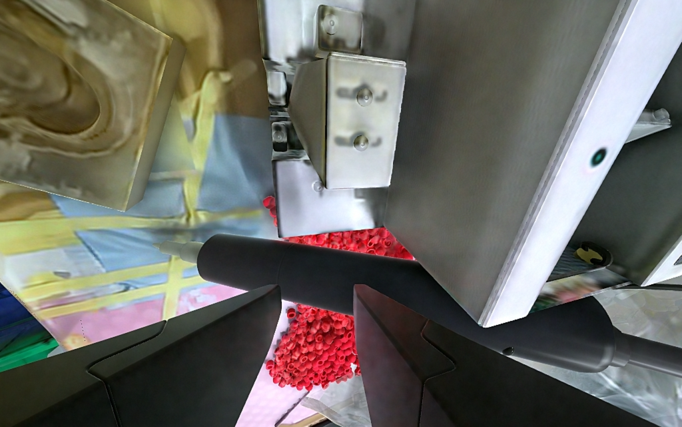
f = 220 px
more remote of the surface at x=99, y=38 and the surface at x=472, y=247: The surface at x=99, y=38.
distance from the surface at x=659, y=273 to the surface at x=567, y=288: 3.9 cm.
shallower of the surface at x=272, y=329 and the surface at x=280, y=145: The surface at x=272, y=329.
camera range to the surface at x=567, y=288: 8.3 cm.
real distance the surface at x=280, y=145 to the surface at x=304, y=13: 4.9 cm.
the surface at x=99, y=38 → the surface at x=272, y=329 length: 15.0 cm.
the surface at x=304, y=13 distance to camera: 7.6 cm.
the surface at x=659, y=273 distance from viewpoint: 8.5 cm.
